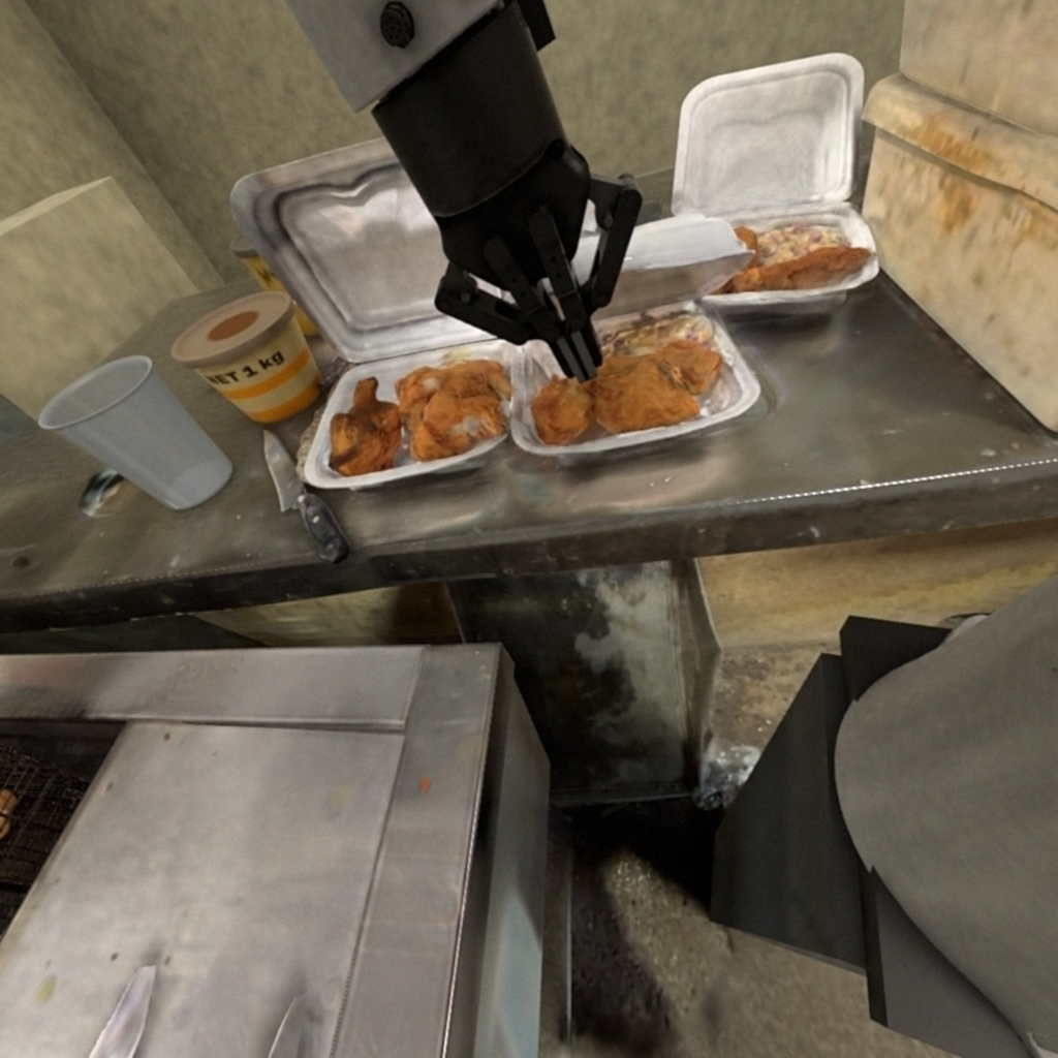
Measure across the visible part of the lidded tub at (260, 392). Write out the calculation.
Real span ≈ 10.7 cm
Edges: (229, 399), (311, 355)
Span in the image = sqrt((311 - 229)^2 + (399 - 355)^2) = 93 px
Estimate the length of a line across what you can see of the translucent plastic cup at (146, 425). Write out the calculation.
Real span ≈ 9.4 cm
Edges: (117, 472), (170, 390)
Span in the image = sqrt((170 - 117)^2 + (472 - 390)^2) = 98 px
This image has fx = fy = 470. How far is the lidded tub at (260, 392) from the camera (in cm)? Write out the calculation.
Distance from the camera = focal length * real span / span in the image = 470 * 10.7 / 93 = 54.1 cm
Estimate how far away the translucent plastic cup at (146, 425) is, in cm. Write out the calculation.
Distance from the camera = focal length * real span / span in the image = 470 * 9.4 / 98 = 45.1 cm
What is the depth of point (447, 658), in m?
0.334
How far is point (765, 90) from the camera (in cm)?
57.7
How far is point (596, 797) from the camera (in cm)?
98.7
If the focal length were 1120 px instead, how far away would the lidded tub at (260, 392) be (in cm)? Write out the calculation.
Distance from the camera = focal length * real span / span in the image = 1120 * 10.7 / 93 = 128.9 cm
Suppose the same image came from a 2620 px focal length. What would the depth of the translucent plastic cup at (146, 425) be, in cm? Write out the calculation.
Distance from the camera = focal length * real span / span in the image = 2620 * 9.4 / 98 = 251.3 cm
